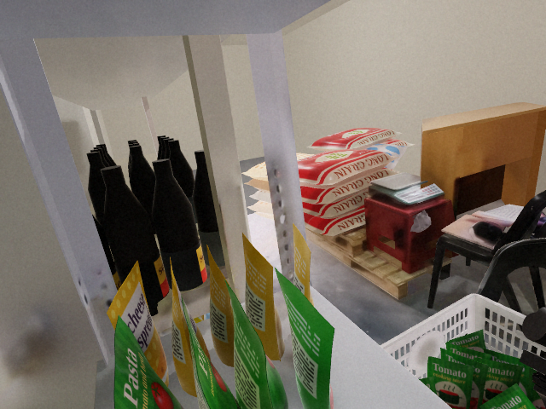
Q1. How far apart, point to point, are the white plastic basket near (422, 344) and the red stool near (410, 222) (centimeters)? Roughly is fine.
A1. ~123 cm

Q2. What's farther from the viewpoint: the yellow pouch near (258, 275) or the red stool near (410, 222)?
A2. The red stool

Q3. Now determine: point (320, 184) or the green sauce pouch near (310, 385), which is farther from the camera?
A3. Point (320, 184)

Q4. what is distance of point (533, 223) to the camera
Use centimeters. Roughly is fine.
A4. ~145 cm

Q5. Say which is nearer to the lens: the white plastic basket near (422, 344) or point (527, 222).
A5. The white plastic basket near (422, 344)

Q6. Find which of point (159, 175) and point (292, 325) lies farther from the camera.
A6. Point (159, 175)

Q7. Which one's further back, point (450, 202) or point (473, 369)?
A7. Point (450, 202)

